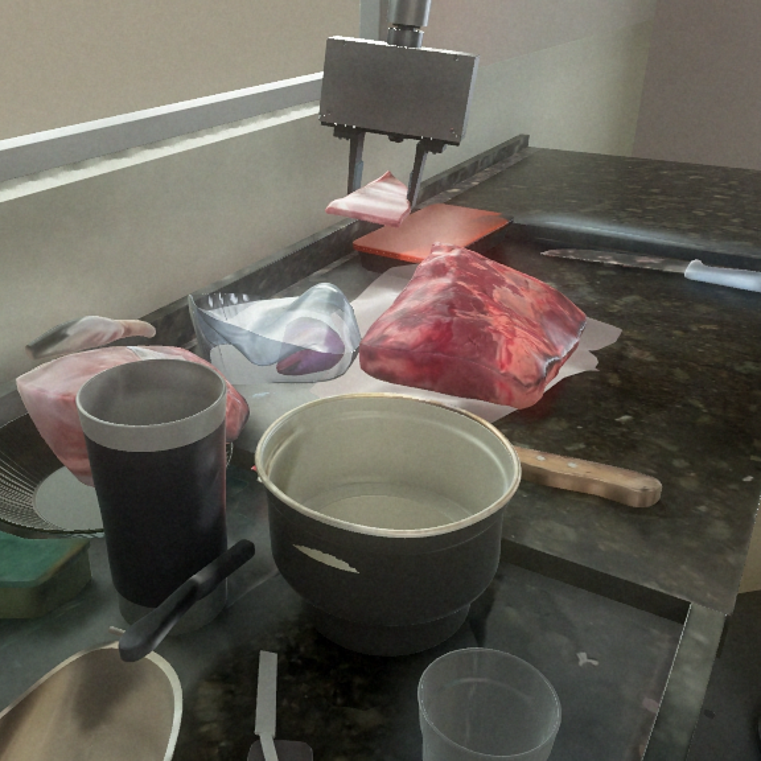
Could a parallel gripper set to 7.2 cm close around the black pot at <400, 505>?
No.
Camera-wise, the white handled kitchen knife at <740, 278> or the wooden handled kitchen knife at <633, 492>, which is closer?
wooden handled kitchen knife
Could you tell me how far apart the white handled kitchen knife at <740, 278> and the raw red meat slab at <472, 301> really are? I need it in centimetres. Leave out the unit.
46.6
